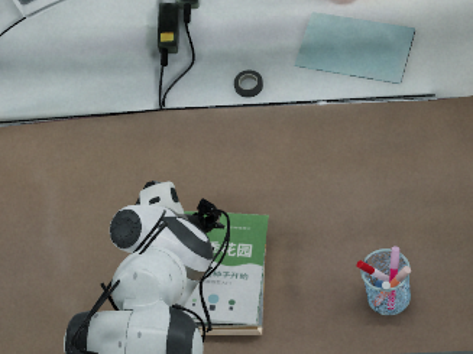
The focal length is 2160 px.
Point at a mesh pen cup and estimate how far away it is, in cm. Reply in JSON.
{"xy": [399, 302], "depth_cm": 408.6}
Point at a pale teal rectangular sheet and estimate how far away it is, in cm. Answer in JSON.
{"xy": [365, 46], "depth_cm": 444.2}
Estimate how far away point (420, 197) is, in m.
4.21
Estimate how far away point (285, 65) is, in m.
4.46
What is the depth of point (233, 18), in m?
4.56
